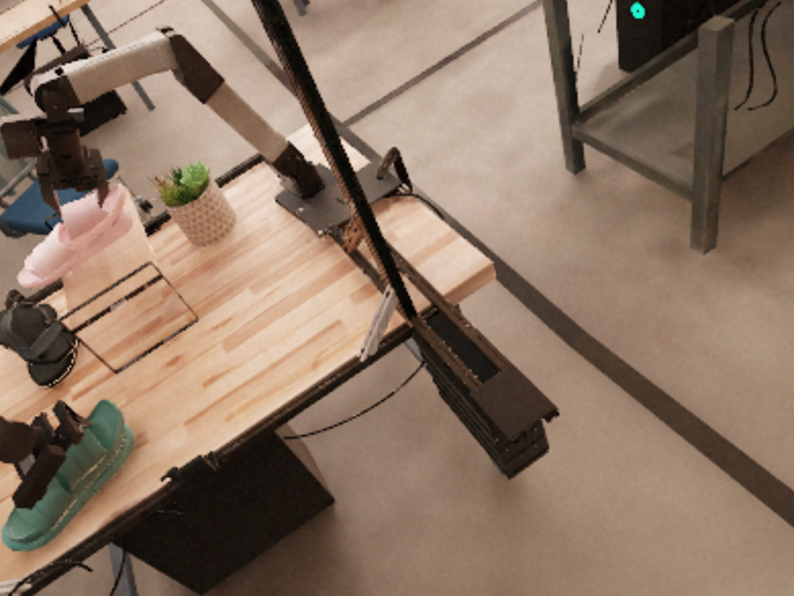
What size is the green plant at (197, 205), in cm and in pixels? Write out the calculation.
Real size ≈ 18.4 cm
Edge pixels: (177, 171), (218, 240)
Size in pixels = √((218 - 177)² + (240 - 171)²) = 80 px
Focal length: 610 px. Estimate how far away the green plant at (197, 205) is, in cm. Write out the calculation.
Distance from the camera = focal length × real size / size in pixels = 610 × 18.4 / 80 = 140.3 cm
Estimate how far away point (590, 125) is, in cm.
213.0
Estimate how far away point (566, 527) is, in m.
1.508
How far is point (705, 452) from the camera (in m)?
1.507
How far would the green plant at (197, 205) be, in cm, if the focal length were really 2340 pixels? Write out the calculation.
Distance from the camera = focal length × real size / size in pixels = 2340 × 18.4 / 80 = 538.2 cm
